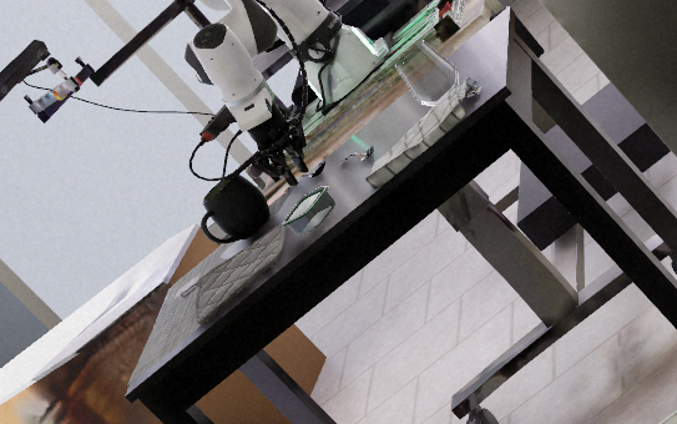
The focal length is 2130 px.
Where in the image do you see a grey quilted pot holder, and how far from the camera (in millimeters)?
[221,292], 3850 millimeters

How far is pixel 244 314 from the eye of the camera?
12.394ft

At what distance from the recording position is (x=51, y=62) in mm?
4322

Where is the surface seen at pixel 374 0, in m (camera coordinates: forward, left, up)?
(4.614, -0.078, 0.456)

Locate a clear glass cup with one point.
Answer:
(423, 60)

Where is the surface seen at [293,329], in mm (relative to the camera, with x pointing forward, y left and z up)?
(5928, 125, -327)

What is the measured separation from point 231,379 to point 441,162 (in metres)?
2.170

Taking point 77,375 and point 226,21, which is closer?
point 226,21

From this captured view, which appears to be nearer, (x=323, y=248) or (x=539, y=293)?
(x=323, y=248)

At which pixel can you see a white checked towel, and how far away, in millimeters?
(440, 122), 3623 millimeters

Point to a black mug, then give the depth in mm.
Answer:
[236,203], 4075 mm

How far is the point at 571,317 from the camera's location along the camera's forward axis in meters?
4.443

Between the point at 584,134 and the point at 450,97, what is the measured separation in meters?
0.479

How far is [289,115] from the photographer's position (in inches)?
184.65

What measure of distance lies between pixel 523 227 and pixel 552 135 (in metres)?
0.430

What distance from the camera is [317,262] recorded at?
373.0cm

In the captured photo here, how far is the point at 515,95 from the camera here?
369.5 centimetres

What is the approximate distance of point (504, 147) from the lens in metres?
3.624

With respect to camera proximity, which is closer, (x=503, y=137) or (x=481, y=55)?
(x=503, y=137)

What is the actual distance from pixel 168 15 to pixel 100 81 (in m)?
0.238

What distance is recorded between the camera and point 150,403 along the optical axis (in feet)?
12.648
